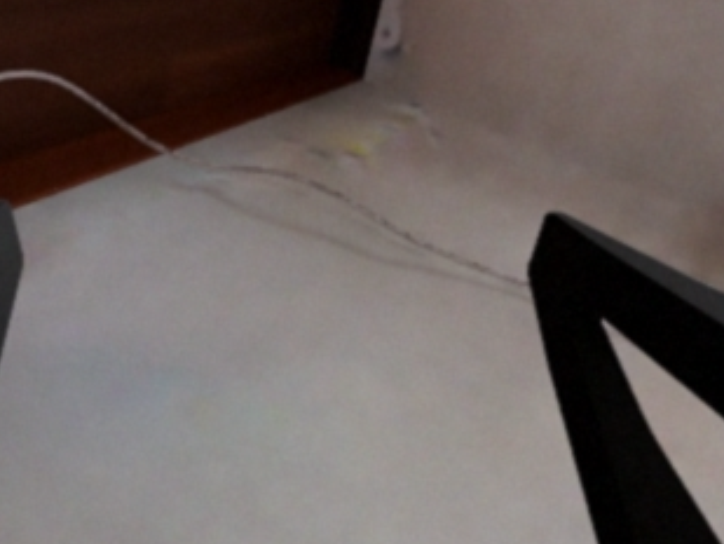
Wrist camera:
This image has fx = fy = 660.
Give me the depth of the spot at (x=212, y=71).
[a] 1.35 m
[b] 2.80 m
a
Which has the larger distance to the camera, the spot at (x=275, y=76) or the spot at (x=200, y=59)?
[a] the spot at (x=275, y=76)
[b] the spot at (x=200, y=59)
a
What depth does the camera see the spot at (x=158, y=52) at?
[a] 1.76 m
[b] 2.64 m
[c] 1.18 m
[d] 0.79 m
c
